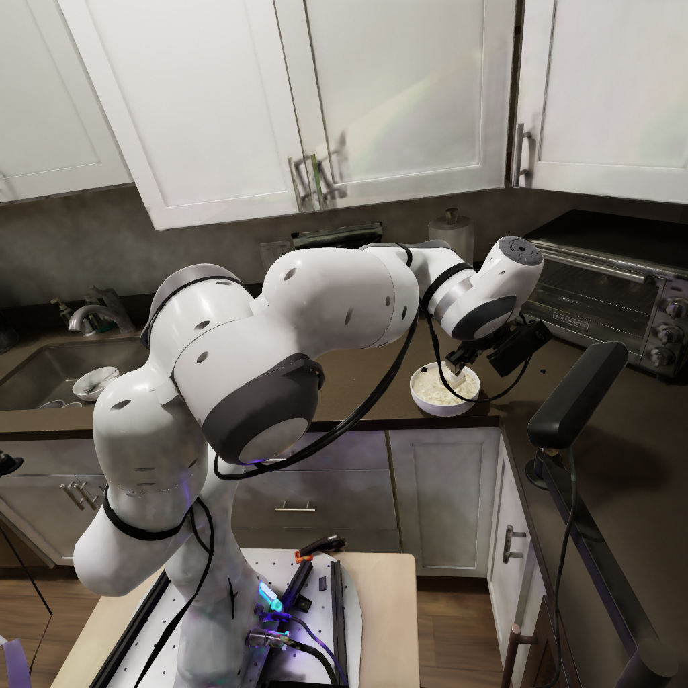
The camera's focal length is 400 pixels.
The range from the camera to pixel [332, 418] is 41 inches.
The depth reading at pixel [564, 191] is 35 inches.
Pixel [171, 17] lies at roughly 33 inches from the camera.
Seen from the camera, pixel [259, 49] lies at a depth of 34 inches.
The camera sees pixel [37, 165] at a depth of 41 inches.
